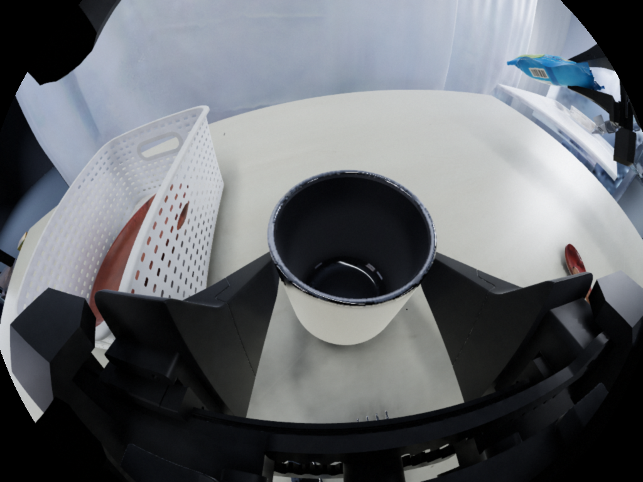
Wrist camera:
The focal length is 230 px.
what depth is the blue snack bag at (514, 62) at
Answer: 15.2 cm, roughly.
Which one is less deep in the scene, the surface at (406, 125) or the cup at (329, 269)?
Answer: The cup at (329, 269).
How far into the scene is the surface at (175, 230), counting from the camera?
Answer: 12.2 cm from the camera.
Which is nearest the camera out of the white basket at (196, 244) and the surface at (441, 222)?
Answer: The white basket at (196, 244), by the look of it.
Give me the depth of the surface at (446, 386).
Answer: Approximately 11.9 cm.
